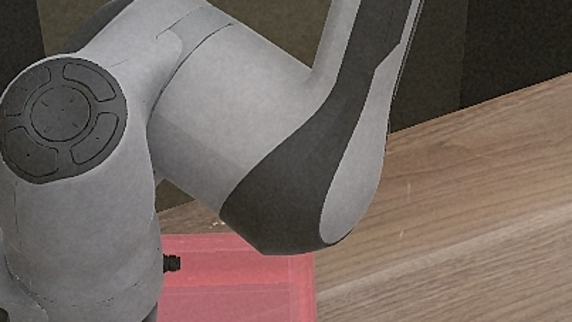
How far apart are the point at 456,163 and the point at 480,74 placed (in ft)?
1.63

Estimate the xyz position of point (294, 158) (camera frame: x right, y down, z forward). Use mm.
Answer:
(5, -1, 1344)

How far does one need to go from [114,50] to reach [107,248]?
10.7 centimetres

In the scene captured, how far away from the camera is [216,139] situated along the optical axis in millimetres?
1363

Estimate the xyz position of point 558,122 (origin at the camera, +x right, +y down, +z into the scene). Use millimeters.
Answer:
(188, -27, 1747)

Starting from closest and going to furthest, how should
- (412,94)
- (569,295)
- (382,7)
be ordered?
(382,7) → (569,295) → (412,94)

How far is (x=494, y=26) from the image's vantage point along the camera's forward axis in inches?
85.06

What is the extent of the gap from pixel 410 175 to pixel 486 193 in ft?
0.17

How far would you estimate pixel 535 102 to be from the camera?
69.13 inches

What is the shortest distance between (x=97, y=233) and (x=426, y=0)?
0.93 metres

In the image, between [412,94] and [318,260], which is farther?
[412,94]

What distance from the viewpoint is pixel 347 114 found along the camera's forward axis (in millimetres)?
1345

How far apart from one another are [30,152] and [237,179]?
0.12 m

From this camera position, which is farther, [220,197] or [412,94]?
[412,94]

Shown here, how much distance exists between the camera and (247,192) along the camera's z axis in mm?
1357

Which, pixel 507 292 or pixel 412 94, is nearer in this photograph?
pixel 507 292

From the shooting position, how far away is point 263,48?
1389 millimetres

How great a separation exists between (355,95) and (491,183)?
39.6 cm

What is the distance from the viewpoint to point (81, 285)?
139.8 cm

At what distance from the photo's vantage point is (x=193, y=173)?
4.520ft

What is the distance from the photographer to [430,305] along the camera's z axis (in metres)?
1.67

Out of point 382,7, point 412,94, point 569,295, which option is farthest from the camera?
point 412,94

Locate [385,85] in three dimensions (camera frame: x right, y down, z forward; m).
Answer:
(0.053, -0.040, 1.363)
